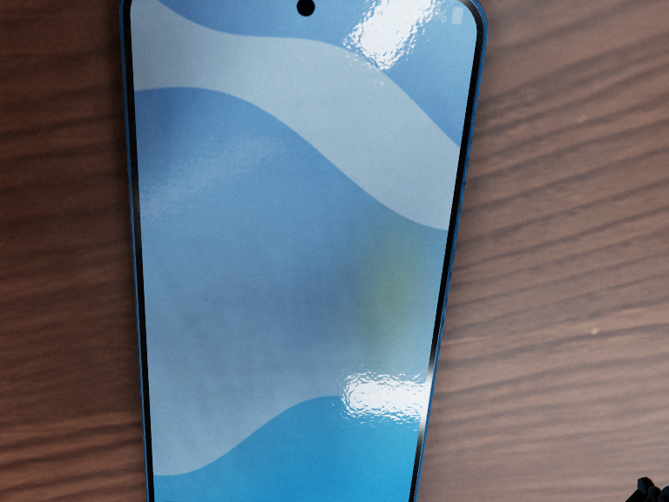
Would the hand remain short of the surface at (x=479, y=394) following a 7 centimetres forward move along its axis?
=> Yes
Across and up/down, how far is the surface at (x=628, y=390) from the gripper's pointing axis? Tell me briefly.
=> Move 9 centimetres to the right and 5 centimetres down.
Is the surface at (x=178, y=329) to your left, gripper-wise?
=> Yes
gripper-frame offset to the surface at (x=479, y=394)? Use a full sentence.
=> You'd move 5 centimetres to the right, 5 centimetres down and 9 centimetres forward.
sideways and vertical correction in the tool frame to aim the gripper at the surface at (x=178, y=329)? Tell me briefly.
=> It's 3 centimetres to the left and 2 centimetres down.
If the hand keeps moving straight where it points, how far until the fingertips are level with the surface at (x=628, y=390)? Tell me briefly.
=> Around 9 centimetres to go.
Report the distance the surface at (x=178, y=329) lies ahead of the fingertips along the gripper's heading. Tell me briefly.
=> About 8 centimetres.
